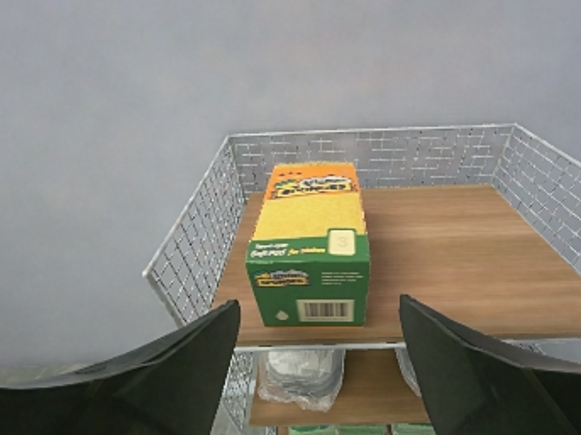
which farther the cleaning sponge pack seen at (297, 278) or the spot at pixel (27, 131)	The spot at pixel (27, 131).
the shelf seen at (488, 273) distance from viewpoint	20.1cm.
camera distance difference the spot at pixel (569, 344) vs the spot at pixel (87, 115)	10.2cm.
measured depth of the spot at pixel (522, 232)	23.1cm.
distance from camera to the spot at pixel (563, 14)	22.5cm.
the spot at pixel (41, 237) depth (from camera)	42.4cm.
